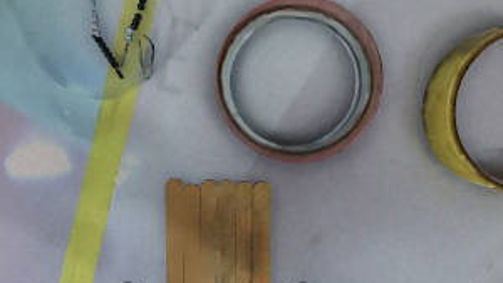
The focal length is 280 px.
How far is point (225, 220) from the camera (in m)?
0.16
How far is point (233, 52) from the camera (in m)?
0.14
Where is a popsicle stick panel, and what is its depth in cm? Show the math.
Pixel: (218, 221)
Edges: (166, 247), (269, 248)
Size in the image = √((269 - 166)² + (248 - 247)²) = 103 px
True size ≈ 5.8 cm
Distance from the camera = focal length · true size / size in the image = 280 · 5.8 / 103 = 15.8 cm
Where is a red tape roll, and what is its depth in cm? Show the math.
Pixel: (295, 7)
Edges: (214, 79), (383, 79)
Size in the image = 383 - 214 = 169 px
True size ≈ 8.5 cm
Distance from the camera = focal length · true size / size in the image = 280 · 8.5 / 169 = 14.1 cm
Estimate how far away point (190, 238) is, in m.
0.16
